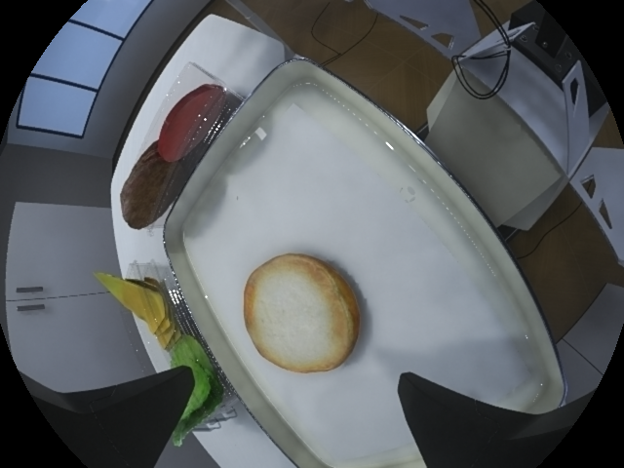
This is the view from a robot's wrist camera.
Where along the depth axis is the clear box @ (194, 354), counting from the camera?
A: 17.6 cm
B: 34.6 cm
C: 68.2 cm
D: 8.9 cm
A: 17.6 cm
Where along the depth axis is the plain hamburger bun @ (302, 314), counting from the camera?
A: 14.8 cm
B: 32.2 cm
A: 14.8 cm
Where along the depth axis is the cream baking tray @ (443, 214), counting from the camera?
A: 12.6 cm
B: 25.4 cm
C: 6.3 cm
A: 12.6 cm
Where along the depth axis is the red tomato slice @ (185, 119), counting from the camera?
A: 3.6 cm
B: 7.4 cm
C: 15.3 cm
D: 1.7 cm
C: 15.3 cm
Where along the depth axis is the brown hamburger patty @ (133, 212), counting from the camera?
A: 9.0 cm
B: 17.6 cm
B: 17.6 cm
